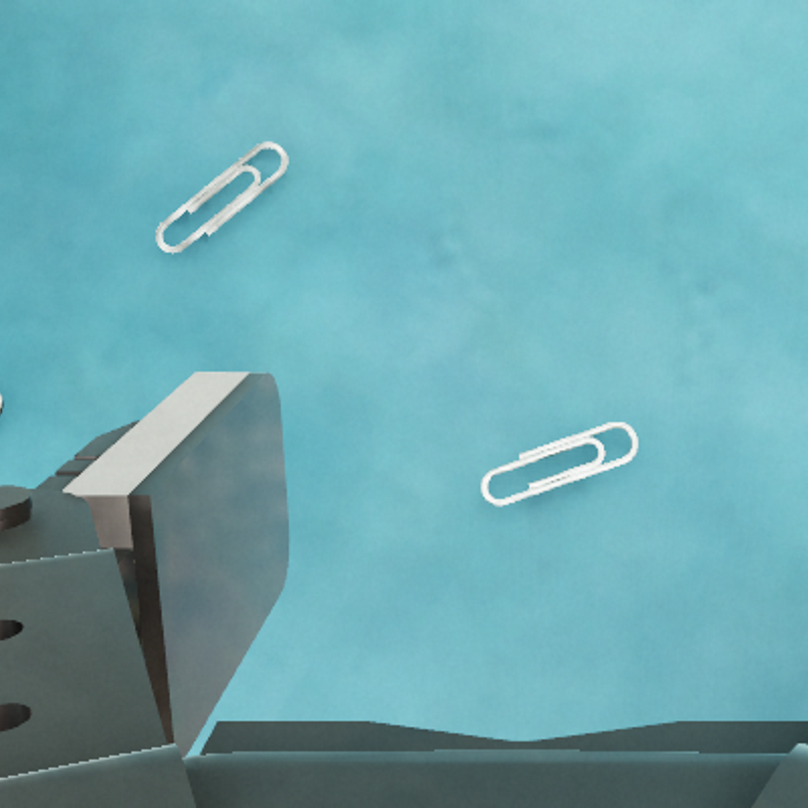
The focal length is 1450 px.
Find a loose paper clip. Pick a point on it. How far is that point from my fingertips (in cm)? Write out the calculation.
Where the fingertips would meet: pixel (570, 480), depth ≈ 13.9 cm
Loose paper clip: pixel (213, 225), depth ≈ 25.8 cm
Ahead = object depth − fingertip depth = 25.8 − 13.9 = 11.9 cm
Right of the fingertips ≈ -6.8 cm
Down from the fingertips ≈ -3.9 cm
Straight-line distance = √(ahead² + right² + down²) = √(11.9² + (-6.8)² + (-3.9)²) = 14.2 cm
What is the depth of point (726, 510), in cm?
24.6
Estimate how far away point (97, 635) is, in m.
0.067
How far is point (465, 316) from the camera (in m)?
0.254
